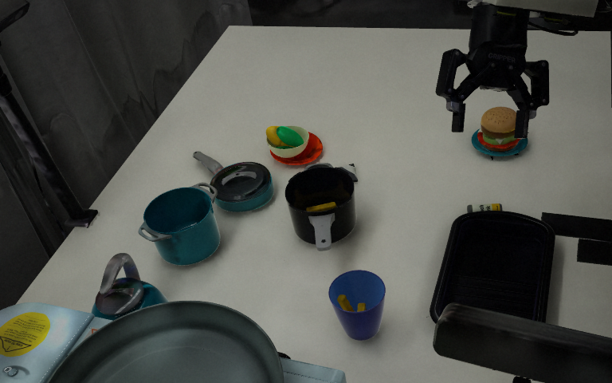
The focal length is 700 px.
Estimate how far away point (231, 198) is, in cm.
123.1
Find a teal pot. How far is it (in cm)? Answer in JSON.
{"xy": [176, 227], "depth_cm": 123.2}
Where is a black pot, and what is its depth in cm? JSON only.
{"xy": [314, 187], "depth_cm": 120.5}
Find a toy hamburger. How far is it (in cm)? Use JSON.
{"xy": [494, 120], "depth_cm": 123.4}
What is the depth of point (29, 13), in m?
1.742
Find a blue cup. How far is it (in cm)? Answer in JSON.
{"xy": [353, 282], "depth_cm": 100.4}
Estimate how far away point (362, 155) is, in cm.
132.4
